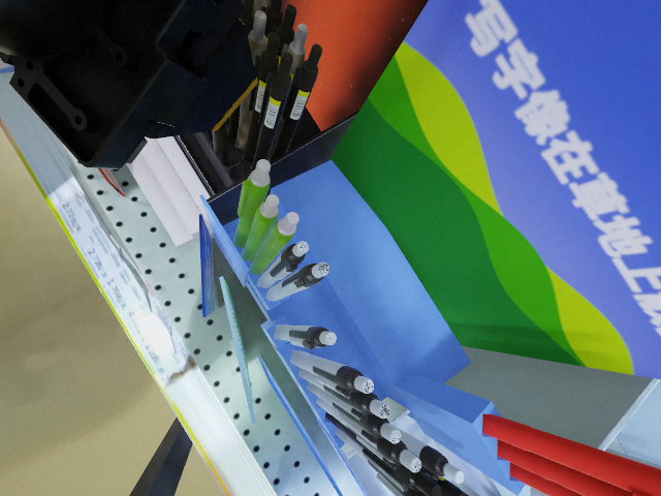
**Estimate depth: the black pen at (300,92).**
It's roughly 169 mm from the lens.

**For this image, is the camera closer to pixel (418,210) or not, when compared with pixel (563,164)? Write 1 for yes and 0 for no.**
0

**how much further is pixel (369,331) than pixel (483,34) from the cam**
Pixel (369,331) is 117 mm farther back.

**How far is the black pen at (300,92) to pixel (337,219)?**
~108 mm

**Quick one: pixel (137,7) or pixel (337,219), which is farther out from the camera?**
Pixel (337,219) is more distant.

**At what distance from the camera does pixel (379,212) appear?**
About 255 mm.

